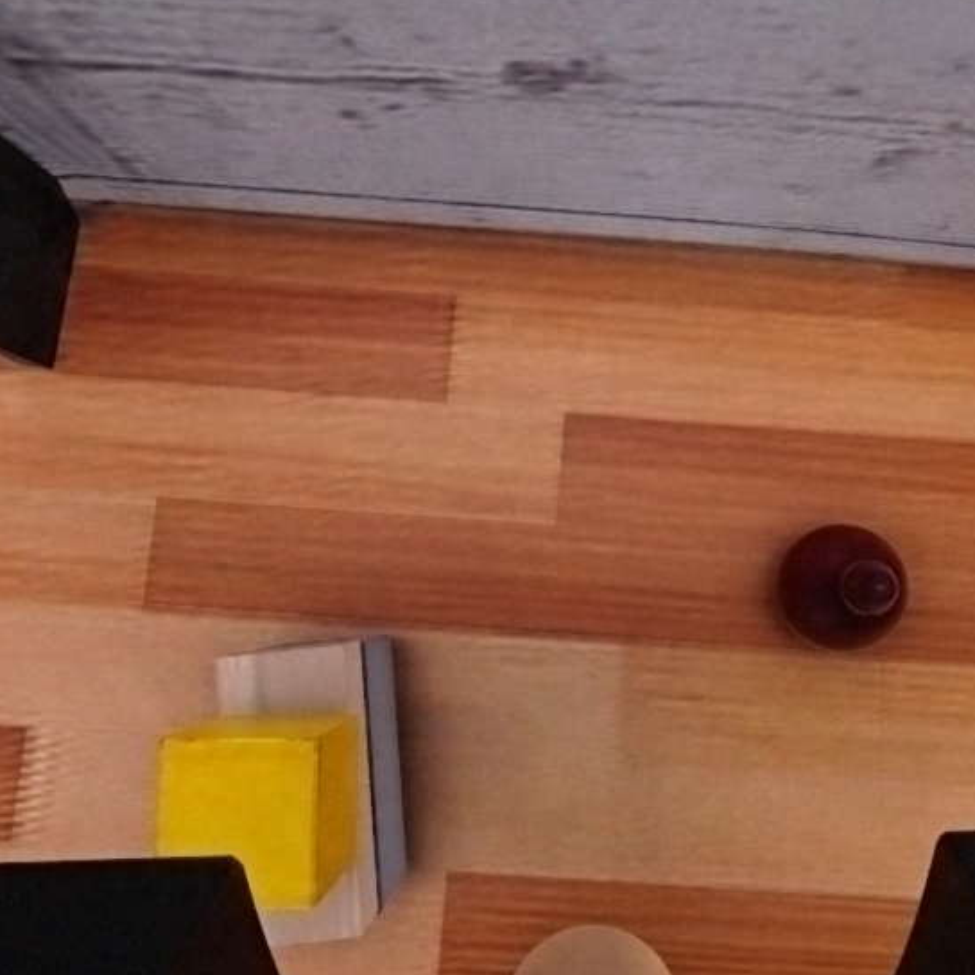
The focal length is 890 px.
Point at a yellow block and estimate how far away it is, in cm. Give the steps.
Position in the image: (264, 809)
Opposite edges: (155, 812), (358, 812)
Span in the image = 358 - 155 = 203 px
Physical span ≈ 3.8 cm
Depth = focal length * physical span / span in the image = 890 * 3.8 / 203 = 16.7 cm
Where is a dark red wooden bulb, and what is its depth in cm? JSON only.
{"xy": [864, 588], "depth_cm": 19.5}
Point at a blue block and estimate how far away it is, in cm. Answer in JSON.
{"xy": [386, 828], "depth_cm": 20.6}
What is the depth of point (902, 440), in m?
0.24
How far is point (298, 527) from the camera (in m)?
0.23
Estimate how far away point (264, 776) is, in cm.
15.6
